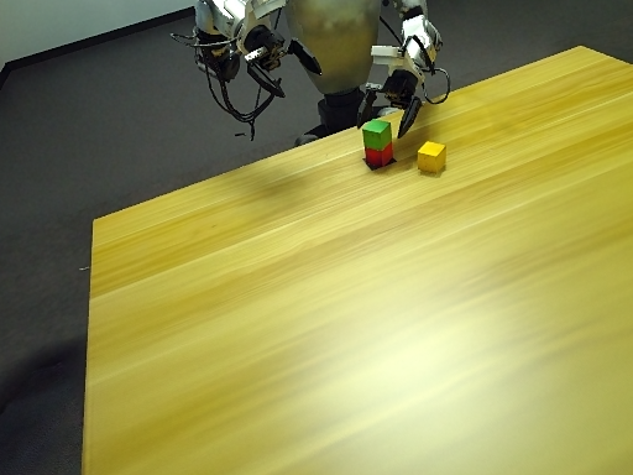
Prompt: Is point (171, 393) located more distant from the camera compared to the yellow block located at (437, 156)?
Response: no

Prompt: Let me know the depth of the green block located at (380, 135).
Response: I'd say 0.796 m.

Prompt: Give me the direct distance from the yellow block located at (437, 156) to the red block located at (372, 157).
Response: About 0.127 m.

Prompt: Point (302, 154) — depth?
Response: 0.938 m from the camera.

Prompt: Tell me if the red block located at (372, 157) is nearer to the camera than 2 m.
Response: yes

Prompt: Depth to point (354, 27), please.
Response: Its depth is about 0.960 m.

